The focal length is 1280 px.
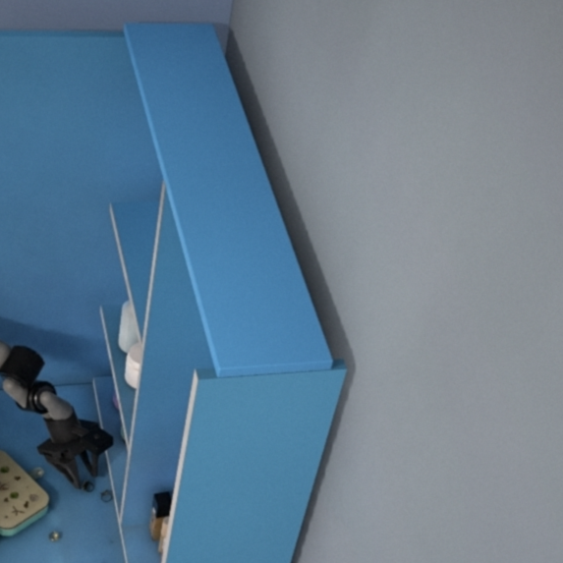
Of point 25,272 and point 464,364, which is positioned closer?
point 464,364

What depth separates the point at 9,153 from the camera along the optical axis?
6.836ft

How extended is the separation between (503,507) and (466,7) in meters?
0.47

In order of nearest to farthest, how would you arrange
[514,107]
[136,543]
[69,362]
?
[514,107]
[136,543]
[69,362]

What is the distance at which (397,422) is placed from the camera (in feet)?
4.72

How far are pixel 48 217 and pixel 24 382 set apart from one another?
285mm

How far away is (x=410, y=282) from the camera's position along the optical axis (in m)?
1.38

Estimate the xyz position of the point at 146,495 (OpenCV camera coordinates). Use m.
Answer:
(-0.233, 0.372, 2.223)

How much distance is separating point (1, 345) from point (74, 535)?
1.185 ft

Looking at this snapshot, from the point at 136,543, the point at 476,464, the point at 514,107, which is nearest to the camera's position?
the point at 514,107

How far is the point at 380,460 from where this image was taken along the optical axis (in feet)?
4.91

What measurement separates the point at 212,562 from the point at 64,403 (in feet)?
1.90

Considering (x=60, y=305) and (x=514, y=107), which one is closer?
(x=514, y=107)

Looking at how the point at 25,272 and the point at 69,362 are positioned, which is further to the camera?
the point at 69,362

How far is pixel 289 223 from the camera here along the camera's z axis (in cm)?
180.2

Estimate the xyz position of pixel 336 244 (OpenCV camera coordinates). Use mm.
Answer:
(69, -47, 1611)

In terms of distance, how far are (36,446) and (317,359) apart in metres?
1.02

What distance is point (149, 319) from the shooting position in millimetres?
1915

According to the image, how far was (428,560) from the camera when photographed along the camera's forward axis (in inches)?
53.88

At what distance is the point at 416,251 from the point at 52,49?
84.3 centimetres

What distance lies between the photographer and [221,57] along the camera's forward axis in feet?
6.41

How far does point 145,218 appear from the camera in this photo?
219.1 cm

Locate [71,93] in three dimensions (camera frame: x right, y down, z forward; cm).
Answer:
(-33.2, -29.6, 203.1)
